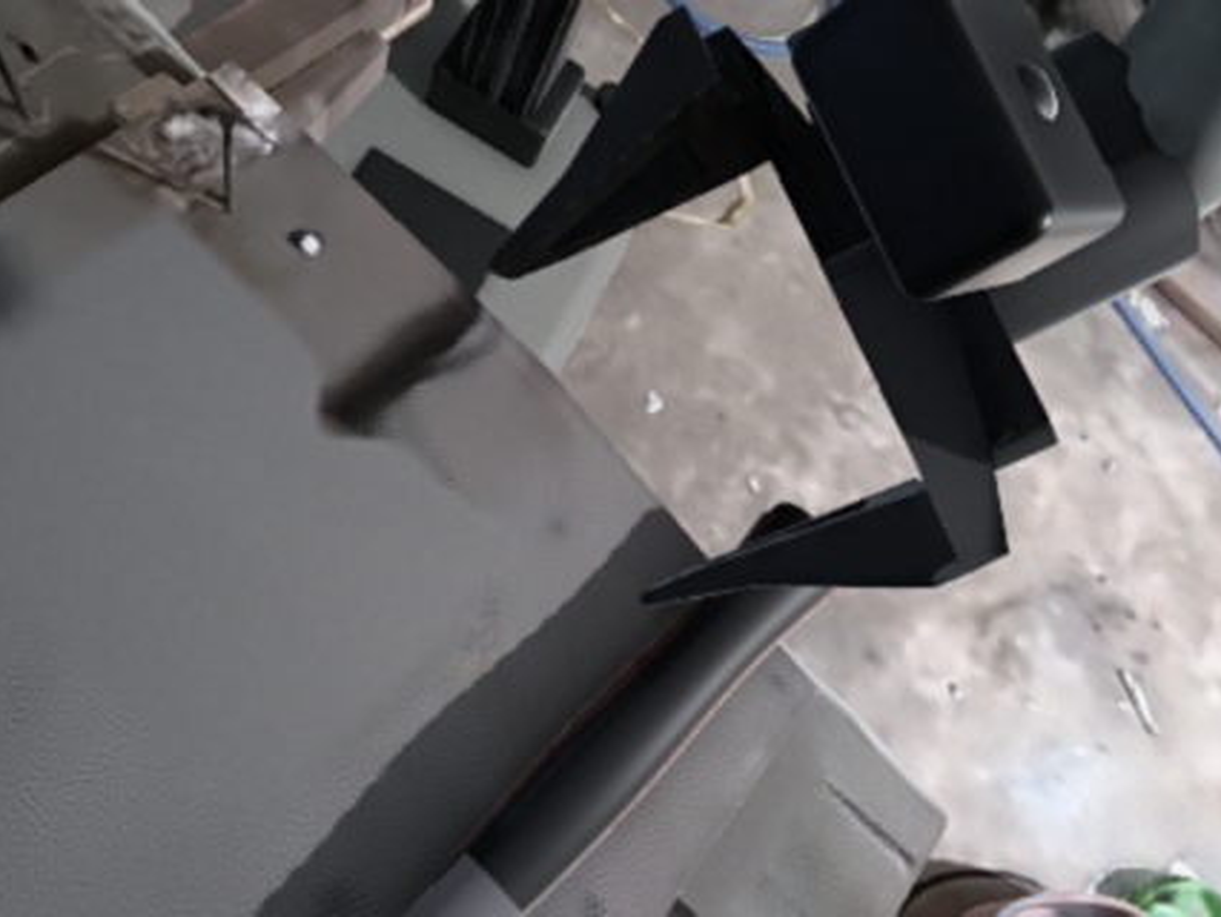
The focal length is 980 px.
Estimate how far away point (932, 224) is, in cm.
12.9
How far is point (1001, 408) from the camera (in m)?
0.197
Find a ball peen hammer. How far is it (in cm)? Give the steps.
Position in the image: (514, 858)
Opposite edges: (581, 713), (653, 784)
Size in the image = √((653 − 581)² + (784 − 713)²) = 101 px
Physical size ≈ 3.3 cm
Distance from the camera = focal length × physical size / size in the image = 980 × 3.3 / 101 = 32.0 cm
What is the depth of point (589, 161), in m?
0.227
